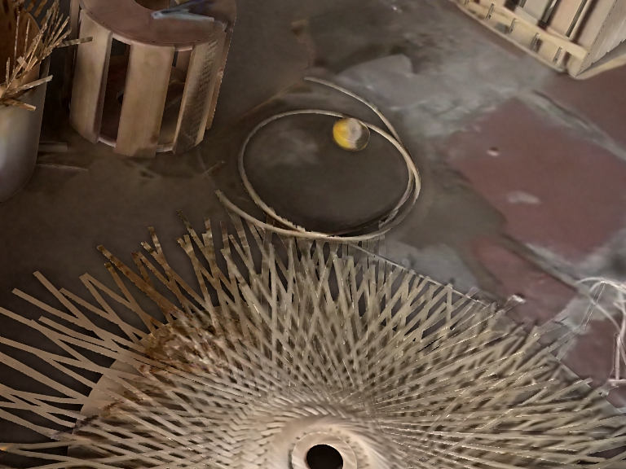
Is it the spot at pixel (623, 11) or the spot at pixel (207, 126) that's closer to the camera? The spot at pixel (207, 126).
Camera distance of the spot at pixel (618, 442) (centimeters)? About 117.6cm.
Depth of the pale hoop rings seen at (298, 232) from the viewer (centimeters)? About 127.4cm.
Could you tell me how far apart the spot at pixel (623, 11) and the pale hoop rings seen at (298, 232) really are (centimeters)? About 71.4cm.
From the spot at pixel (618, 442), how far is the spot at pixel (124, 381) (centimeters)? About 54.0cm.
